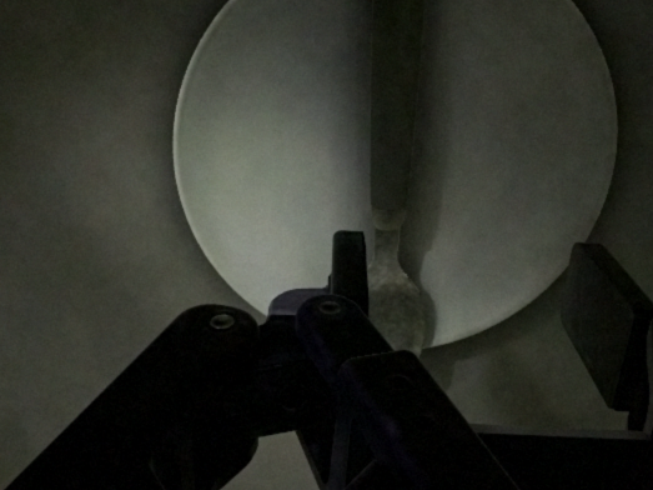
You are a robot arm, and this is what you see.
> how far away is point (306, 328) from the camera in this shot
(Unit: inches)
4.6in
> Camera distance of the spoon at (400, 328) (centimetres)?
24.5cm
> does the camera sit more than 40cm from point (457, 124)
no
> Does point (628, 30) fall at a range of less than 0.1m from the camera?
no
